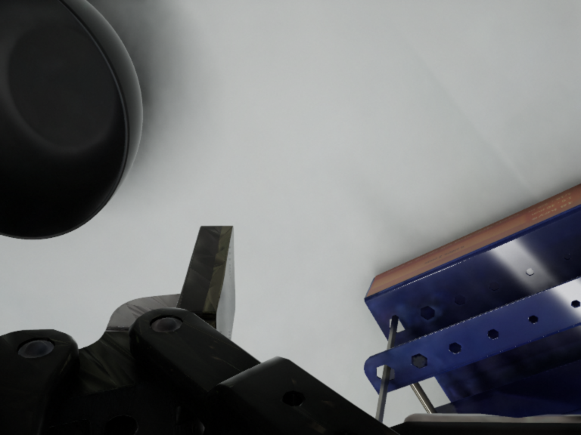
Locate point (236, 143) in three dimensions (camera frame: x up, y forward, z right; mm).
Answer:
(48, 439, -35)

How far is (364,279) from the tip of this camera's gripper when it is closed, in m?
0.285

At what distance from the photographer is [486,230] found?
40.1 cm

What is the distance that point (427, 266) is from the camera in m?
0.405

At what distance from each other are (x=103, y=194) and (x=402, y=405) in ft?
0.818

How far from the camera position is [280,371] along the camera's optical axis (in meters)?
0.088

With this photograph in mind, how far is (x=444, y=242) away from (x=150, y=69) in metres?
0.217

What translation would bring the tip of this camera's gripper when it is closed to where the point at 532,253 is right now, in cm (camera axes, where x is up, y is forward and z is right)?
(-1.4, 20.8, 10.3)

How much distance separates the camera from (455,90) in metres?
0.384

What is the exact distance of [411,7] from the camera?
375 mm

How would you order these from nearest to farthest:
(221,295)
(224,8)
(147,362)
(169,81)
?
(147,362) → (221,295) → (224,8) → (169,81)

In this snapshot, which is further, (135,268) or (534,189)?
(135,268)

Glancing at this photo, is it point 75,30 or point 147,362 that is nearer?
point 147,362

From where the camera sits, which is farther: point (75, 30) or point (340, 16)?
point (75, 30)

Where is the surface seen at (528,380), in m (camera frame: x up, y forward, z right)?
(-0.095, 0.394, 0.138)

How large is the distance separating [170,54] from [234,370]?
36.5 centimetres

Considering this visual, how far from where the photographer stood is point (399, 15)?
379mm

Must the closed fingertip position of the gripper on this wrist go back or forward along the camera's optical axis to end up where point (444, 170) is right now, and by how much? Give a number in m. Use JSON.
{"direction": "forward", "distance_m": 0.239}

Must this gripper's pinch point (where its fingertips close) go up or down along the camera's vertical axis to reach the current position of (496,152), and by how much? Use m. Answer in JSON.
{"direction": "up", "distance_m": 0.043}

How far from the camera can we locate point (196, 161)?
17.83 inches

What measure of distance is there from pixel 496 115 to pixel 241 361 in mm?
321

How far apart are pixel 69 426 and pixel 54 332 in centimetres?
1.4

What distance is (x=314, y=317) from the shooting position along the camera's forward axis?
0.470 metres

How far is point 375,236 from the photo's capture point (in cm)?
43.3

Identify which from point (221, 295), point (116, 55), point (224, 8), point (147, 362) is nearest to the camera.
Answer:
point (147, 362)

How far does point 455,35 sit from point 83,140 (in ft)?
0.842

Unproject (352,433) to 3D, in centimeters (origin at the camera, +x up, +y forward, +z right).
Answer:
(-2.5, 7.8, 0.7)
